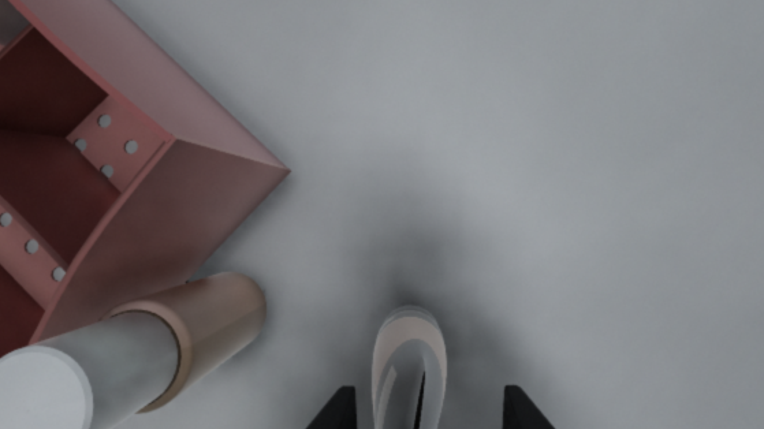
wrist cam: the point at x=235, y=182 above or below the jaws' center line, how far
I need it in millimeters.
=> 19 millimetres up
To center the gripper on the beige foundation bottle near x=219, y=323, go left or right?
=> left
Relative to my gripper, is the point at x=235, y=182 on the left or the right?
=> left
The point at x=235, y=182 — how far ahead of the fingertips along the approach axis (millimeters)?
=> about 78 millimetres
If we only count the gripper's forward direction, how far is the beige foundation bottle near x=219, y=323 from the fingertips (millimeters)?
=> about 55 millimetres
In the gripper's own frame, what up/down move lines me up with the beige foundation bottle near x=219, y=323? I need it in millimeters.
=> 19 millimetres down
